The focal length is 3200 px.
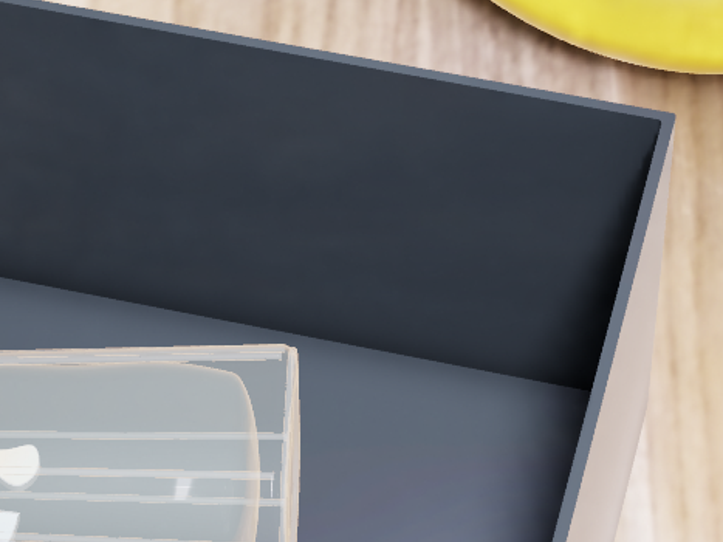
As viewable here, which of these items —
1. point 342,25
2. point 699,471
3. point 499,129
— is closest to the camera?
point 499,129

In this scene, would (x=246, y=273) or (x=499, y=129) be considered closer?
(x=499, y=129)

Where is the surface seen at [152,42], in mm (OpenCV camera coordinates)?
(-35, -38, 538)

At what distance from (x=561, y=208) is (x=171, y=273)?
80mm

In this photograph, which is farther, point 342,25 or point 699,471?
point 342,25

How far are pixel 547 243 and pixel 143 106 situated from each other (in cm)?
7.4

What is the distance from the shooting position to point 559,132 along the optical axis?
20.83 inches

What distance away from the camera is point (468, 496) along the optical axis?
56.4 centimetres

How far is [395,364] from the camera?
1.914ft

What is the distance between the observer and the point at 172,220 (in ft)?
1.877

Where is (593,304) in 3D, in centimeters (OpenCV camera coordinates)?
(4.1, 0.6, 56.0)

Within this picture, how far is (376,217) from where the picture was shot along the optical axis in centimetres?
55.7

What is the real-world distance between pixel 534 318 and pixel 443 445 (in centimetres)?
2.8

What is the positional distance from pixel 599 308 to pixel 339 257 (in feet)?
0.155

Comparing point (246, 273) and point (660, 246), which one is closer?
point (660, 246)

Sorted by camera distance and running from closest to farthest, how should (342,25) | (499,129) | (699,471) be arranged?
1. (499,129)
2. (699,471)
3. (342,25)

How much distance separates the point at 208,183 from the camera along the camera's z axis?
562 millimetres

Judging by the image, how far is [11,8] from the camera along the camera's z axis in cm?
54.0

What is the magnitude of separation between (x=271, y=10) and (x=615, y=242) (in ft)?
0.420

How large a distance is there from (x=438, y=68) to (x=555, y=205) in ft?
0.327

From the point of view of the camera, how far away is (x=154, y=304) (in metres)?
0.592

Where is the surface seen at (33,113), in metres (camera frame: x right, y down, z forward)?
(-0.057, -0.028, 0.559)

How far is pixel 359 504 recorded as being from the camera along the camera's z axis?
0.563 m
